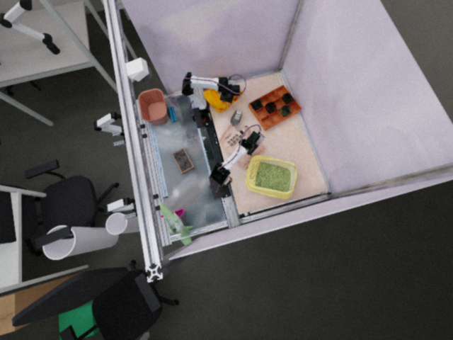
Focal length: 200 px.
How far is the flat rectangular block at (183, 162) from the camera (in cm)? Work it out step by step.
True size ≈ 19.1 cm
Endpoints: (177, 150), (188, 171)
Size in pixels = √((188 − 177)² + (171 − 150)²) = 24 px
Depth = focal length × true size / size in pixels = 200 × 19.1 / 24 = 159.2 cm
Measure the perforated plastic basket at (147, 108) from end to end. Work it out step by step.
True size ≈ 29.0 cm
Endpoints: (149, 89), (156, 125)
Size in pixels = √((156 − 149)² + (125 − 89)²) = 37 px
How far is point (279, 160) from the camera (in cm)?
147.4
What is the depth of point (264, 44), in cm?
157.0
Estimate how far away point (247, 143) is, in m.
1.216
